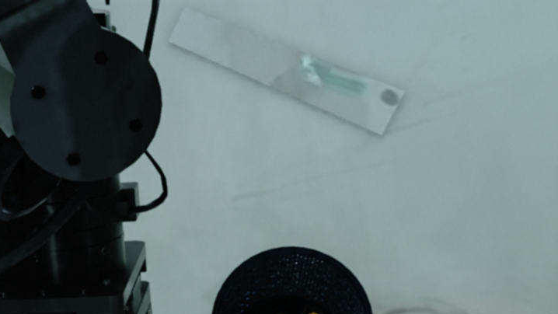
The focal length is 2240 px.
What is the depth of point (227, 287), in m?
1.220
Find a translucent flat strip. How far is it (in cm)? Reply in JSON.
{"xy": [222, 38], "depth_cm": 135.3}
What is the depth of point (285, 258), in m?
1.241
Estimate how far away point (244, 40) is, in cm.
135.3
